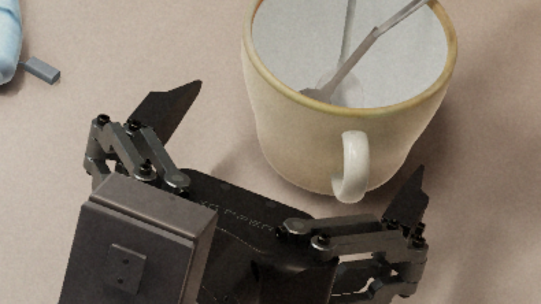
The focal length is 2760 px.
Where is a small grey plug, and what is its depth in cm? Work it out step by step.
Pixel: (48, 76)
Edge pixels: (26, 61), (58, 79)
Size in pixels = √((58 - 26)² + (79 - 61)²) = 37 px
Real size ≈ 1.7 cm
Depth = focal length × real size / size in pixels = 2760 × 1.7 / 37 = 126.8 cm
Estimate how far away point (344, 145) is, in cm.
115.0
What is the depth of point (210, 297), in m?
1.02
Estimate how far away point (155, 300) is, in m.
0.95
